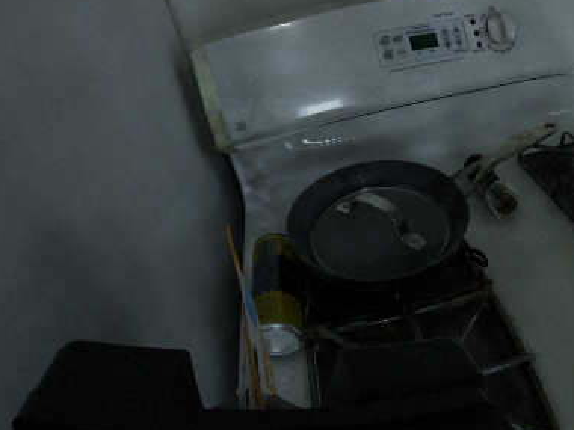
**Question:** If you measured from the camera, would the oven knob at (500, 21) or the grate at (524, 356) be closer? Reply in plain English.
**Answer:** Should be the grate.

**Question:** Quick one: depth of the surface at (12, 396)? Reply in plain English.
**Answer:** 4.8 inches.

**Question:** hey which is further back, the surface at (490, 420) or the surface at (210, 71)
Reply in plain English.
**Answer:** The farther one is the surface at (210, 71).

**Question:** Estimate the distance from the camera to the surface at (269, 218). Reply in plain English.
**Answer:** I'd say 22.8 inches.

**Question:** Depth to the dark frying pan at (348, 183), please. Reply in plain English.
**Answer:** Somewhere near 19.1 inches.

